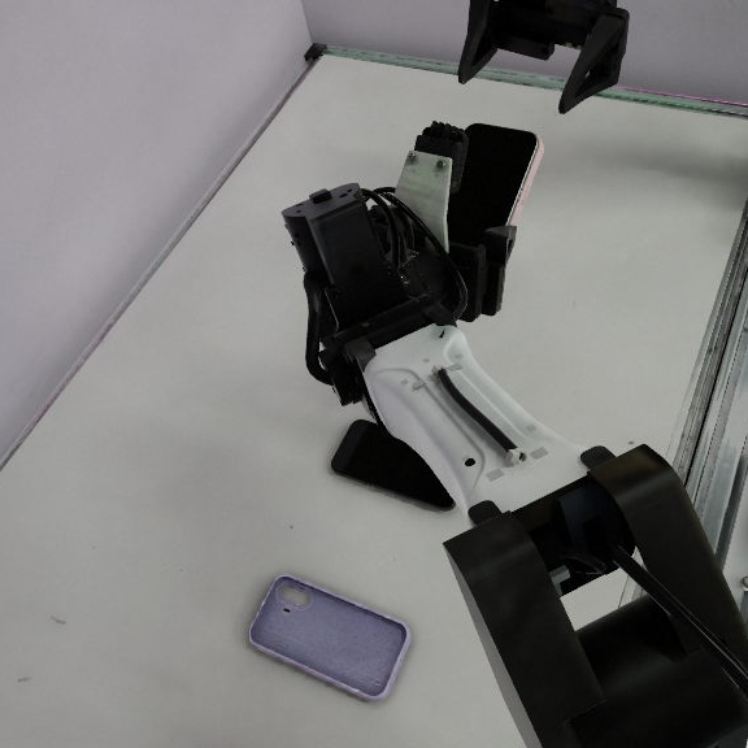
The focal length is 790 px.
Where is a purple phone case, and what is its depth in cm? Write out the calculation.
Pixel: (340, 623)
Endpoints: (313, 674), (346, 597)
Span in pixels = √((346 - 313)² + (674 - 597)²) = 84 px
Actual span ≈ 7.7 cm
Depth = focal length × actual span / span in pixels = 790 × 7.7 / 84 = 72.4 cm
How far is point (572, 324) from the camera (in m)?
0.929
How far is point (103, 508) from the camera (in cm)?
89.1
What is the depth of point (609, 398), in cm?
86.5
